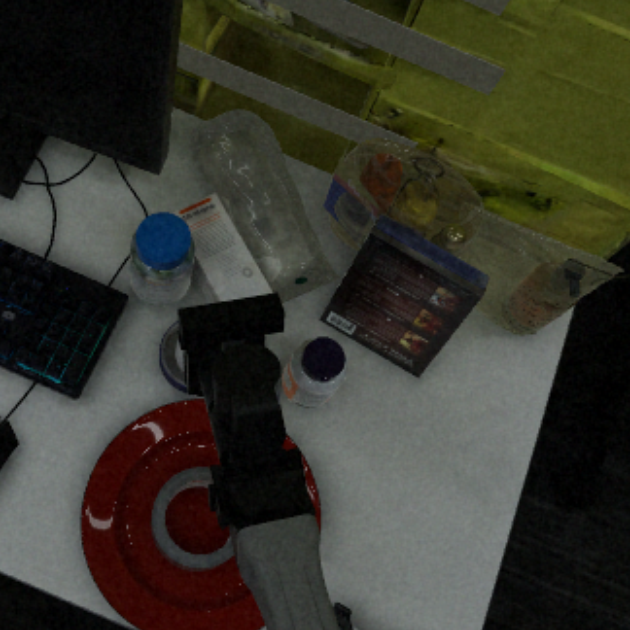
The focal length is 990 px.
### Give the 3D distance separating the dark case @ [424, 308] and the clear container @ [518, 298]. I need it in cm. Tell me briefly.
approx 12.5 cm

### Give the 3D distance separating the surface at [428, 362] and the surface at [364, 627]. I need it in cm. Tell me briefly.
approx 30.1 cm

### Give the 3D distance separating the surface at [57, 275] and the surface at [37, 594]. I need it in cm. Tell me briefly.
approx 82.3 cm

